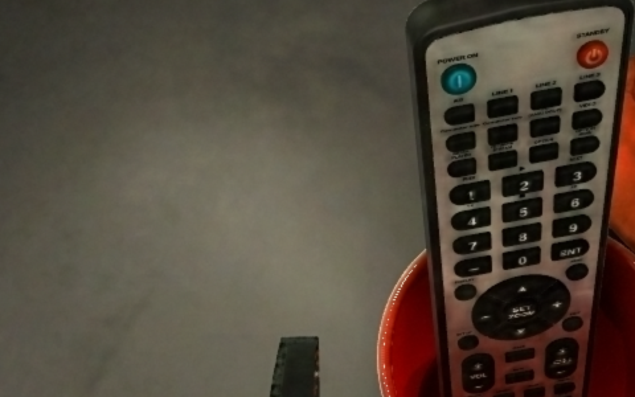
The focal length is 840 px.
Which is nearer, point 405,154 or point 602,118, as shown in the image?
point 602,118

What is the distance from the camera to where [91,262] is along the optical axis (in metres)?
0.393

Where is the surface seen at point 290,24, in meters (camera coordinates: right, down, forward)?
(-0.014, -0.090, 0.434)

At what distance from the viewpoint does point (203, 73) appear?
1.404 ft

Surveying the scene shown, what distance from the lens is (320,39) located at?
0.429 m

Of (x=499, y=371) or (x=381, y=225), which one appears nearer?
(x=499, y=371)

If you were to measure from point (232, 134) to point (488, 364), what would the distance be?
0.191 m

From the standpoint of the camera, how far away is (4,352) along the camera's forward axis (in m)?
0.380

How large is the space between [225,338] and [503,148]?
0.652 ft

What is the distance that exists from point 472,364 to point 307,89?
19.0 cm

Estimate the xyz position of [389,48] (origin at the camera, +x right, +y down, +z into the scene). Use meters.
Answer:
(0.036, -0.076, 0.422)

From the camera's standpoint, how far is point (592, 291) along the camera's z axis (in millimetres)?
253

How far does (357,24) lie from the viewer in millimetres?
430

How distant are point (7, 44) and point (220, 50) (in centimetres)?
11.6

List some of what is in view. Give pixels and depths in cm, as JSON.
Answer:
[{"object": "remote control", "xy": [507, 355], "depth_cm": 26.9}]

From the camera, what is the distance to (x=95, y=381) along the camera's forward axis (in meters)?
0.370

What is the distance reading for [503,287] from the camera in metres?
0.245

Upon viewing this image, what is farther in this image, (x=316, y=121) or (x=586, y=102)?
(x=316, y=121)
